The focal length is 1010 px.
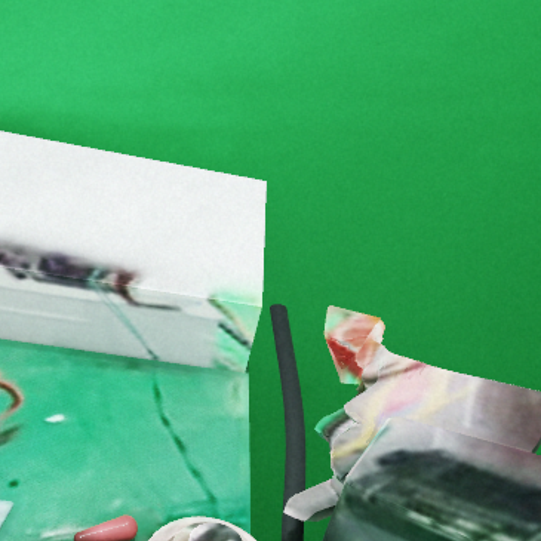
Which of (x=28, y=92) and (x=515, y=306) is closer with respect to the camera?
(x=28, y=92)

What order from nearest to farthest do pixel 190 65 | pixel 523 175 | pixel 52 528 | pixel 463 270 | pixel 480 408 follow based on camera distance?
pixel 52 528
pixel 480 408
pixel 190 65
pixel 523 175
pixel 463 270

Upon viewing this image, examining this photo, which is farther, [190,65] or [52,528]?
[190,65]

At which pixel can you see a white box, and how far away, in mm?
[108, 239], 665 mm

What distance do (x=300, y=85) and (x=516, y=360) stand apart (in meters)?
0.438

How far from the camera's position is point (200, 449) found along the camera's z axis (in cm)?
61.8

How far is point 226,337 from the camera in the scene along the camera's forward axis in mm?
659

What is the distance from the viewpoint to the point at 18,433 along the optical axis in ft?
1.971

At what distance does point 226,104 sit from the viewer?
78.3 centimetres

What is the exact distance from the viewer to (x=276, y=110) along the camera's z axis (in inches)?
31.36

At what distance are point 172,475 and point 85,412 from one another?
7.0 centimetres

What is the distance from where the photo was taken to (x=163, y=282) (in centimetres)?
64.2

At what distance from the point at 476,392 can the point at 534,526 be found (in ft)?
0.394

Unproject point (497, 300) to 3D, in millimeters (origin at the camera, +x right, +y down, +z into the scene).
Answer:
(226, 29, 996)

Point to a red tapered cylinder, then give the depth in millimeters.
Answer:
(89, 535), 542 millimeters

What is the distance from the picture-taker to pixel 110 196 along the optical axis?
702mm

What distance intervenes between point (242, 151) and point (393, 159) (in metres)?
0.132

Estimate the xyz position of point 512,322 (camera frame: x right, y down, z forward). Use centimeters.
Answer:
(24.8, 5.3, 102.2)

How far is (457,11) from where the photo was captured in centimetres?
77.5
